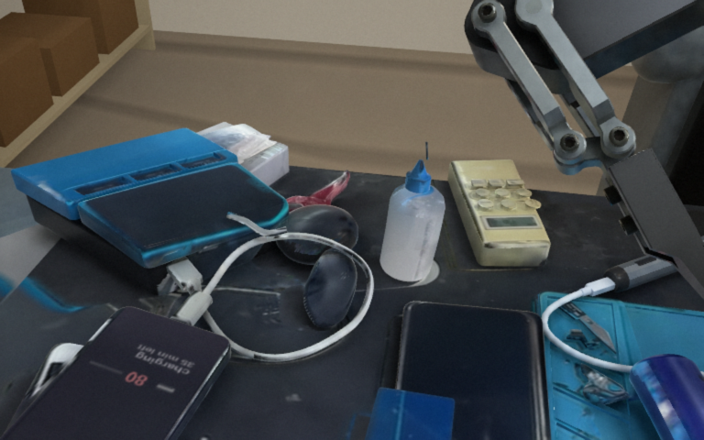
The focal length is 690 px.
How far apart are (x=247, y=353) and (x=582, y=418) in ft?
0.627

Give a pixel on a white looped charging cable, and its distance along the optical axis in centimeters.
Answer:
[197,300], 41.0 centimeters

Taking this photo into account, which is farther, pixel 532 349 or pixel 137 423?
pixel 532 349

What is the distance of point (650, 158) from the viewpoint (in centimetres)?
19.4

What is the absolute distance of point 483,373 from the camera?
0.389 m

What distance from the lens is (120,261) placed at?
0.457 metres

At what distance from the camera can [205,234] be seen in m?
0.446

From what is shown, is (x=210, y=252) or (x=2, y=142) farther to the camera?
(x=2, y=142)

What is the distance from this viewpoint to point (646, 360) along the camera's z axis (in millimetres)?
364

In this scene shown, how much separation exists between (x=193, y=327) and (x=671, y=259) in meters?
0.266

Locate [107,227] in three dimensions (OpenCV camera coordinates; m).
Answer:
(-0.155, 0.005, 0.440)

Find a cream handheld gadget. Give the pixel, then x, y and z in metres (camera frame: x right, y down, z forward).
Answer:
(492, 233), at (0.097, 0.009, 0.479)

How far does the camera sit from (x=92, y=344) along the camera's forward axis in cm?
37.3

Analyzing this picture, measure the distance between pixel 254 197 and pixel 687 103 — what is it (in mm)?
413

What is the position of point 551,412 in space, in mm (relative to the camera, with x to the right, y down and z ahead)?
(109, 105, 377)

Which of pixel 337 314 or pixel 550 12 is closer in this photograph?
pixel 550 12

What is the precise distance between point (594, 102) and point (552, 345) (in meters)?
0.259

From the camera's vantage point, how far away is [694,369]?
36.1cm

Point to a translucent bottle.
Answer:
(413, 253)

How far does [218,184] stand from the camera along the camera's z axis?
0.486m
